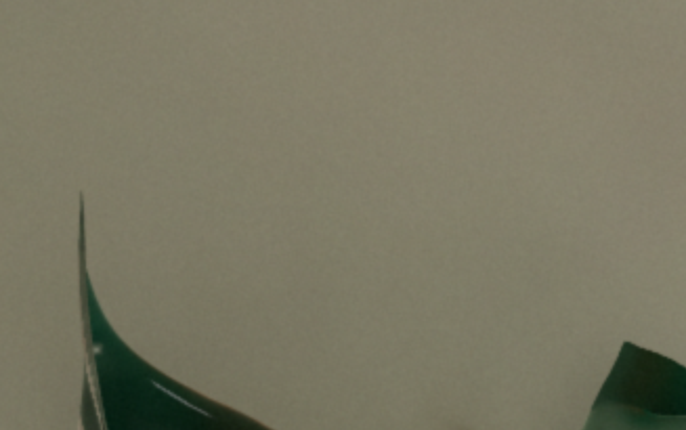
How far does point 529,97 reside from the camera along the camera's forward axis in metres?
0.352

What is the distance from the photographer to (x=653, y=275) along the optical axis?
32.3 centimetres

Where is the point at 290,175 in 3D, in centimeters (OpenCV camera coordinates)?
(-1.0, -0.7, 30.6)

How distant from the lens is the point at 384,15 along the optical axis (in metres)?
0.354

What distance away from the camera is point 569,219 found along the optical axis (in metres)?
0.326

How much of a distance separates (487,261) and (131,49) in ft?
0.259

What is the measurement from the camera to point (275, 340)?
275 millimetres

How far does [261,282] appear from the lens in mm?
284

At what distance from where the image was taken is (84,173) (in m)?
0.288

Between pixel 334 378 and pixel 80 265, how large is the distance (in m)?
0.110

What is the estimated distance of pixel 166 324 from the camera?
26.9 cm

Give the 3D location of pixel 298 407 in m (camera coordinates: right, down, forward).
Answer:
(-0.007, 0.031, 0.266)

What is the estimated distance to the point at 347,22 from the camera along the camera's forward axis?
0.348 meters

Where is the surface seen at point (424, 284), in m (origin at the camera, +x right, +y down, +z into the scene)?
(0.015, 0.013, 0.298)

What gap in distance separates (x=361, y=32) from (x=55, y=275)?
4.11 inches
